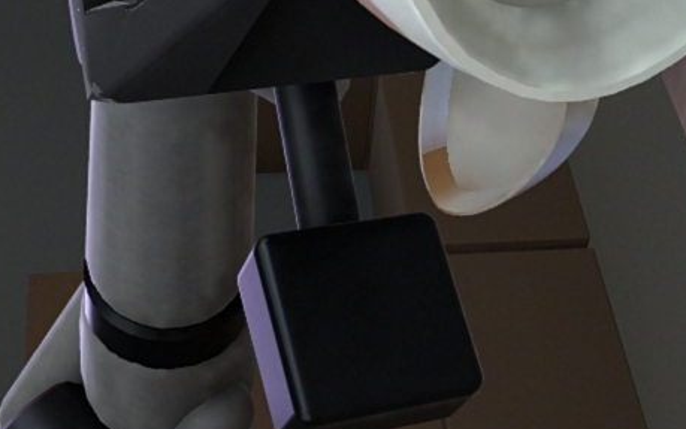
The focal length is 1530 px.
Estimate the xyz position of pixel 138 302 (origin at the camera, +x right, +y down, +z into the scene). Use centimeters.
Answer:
(-7.3, 3.1, 55.5)

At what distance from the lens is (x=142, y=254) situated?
53.4 cm

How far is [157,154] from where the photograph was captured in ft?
1.62

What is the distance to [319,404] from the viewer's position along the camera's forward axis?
0.31 metres

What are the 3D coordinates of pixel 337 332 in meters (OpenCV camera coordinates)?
(-0.001, 0.024, 0.315)

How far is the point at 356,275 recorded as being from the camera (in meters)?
0.32

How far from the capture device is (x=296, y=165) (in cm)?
33.4

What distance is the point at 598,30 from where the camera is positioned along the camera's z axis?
0.773 feet

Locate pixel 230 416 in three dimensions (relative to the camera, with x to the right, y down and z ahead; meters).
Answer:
(-0.044, 0.079, 0.609)

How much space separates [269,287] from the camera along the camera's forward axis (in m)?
0.32

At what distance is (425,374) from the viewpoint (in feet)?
1.04

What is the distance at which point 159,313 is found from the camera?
55.8 cm
